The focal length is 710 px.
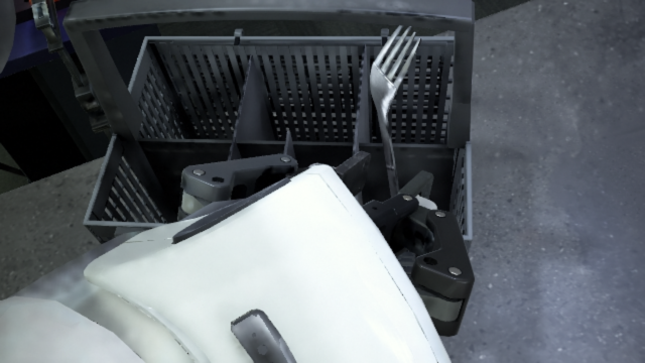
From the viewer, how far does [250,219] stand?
163mm

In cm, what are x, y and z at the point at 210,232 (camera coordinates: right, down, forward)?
(-2.6, 1.2, 16.6)

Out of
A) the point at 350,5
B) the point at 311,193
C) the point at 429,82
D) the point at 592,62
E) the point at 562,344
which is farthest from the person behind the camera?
the point at 592,62

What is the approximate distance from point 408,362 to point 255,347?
3.6 cm

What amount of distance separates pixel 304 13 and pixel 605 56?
34.3 centimetres

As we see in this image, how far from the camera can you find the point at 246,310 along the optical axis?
16.6 centimetres

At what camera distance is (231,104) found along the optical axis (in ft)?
1.722

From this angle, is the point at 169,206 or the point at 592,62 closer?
the point at 169,206

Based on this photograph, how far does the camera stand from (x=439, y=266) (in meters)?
0.272

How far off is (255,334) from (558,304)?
1.146 feet

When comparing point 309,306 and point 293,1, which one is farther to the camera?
point 293,1

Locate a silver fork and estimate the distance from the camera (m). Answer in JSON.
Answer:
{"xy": [379, 81], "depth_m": 0.400}

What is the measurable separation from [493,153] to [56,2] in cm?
42.7

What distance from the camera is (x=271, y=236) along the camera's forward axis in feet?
0.532

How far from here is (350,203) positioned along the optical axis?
0.168 meters

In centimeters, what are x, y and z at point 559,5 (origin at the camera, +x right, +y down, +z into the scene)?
(20.7, -15.3, 61.9)

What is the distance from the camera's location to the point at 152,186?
1.594 feet

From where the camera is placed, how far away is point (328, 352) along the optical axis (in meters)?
0.164
